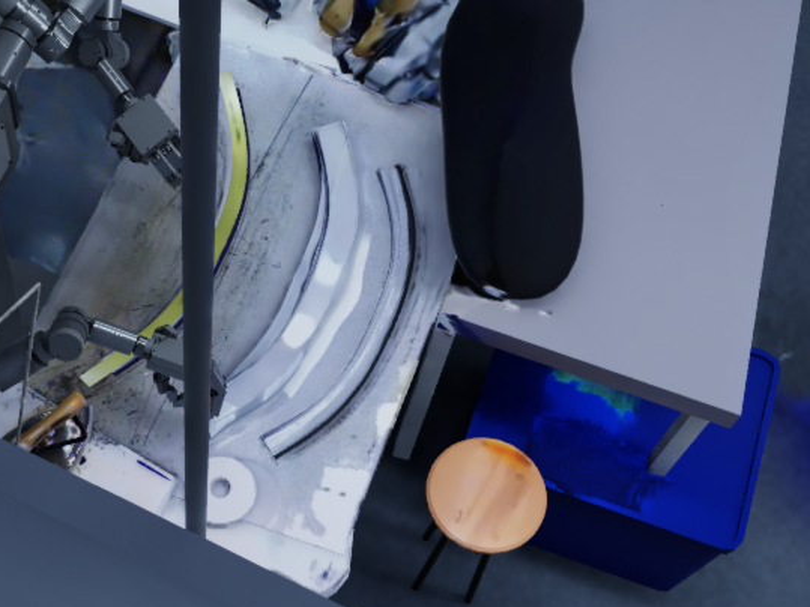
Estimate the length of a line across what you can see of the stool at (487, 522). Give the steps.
Physical size ~ 24.2 cm
Edge pixels: (429, 511), (534, 532)
Apparent size = sqrt((534 - 429)**2 + (532 - 511)**2) = 107 px
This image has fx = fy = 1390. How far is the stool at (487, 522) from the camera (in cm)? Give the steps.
Distance from the camera = focal length * physical size / apparent size = 1390 * 24.2 / 107 = 314.4 cm
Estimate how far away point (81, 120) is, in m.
4.219
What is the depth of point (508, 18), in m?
3.223
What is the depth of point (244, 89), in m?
3.359
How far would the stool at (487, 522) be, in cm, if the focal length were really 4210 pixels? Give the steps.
Distance from the camera = focal length * physical size / apparent size = 4210 * 24.2 / 107 = 952.2 cm
